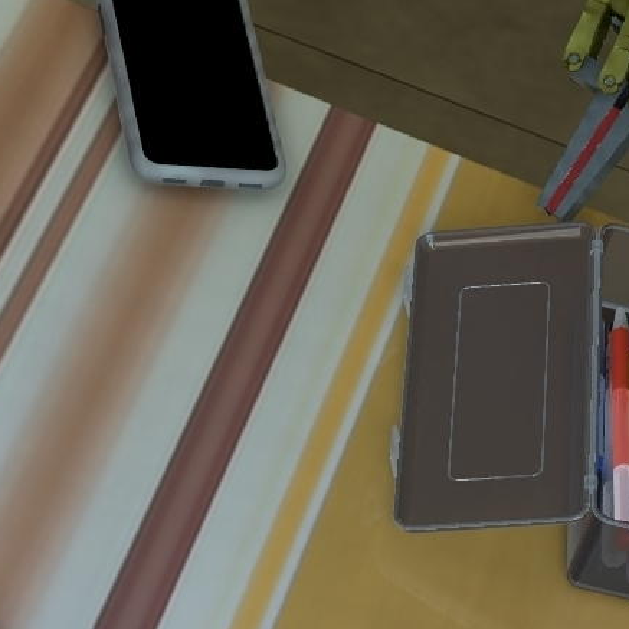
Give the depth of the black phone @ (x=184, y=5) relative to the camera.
1.69 meters
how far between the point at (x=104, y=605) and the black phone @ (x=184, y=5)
0.37 meters
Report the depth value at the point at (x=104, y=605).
1.43 meters
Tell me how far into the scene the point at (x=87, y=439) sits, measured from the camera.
1.49 meters
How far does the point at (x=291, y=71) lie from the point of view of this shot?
2.87 meters
